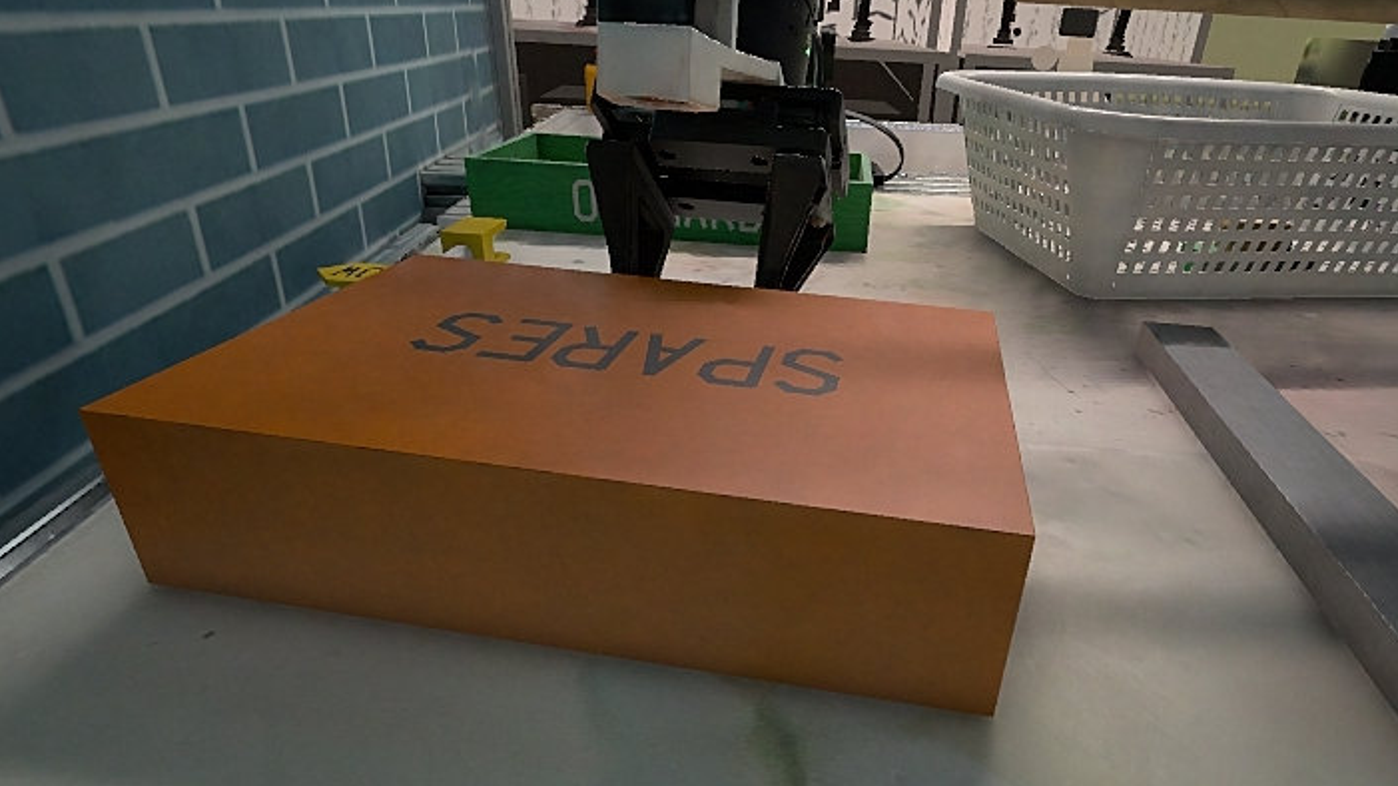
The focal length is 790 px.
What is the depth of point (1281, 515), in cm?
25.3
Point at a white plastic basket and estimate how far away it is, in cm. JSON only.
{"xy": [1087, 216], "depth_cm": 44.6}
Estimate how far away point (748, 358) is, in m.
0.236
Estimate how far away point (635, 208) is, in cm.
31.4
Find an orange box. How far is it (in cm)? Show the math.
Position in the image: (621, 395)
Endpoints: (144, 380), (1032, 521)
Apparent size = √((1032 − 144)² + (521 − 380)²) = 899 px
Actual size ≈ 22.1 cm
Distance from the camera = focal length × actual size / apparent size = 790 × 22.1 / 899 = 19.4 cm
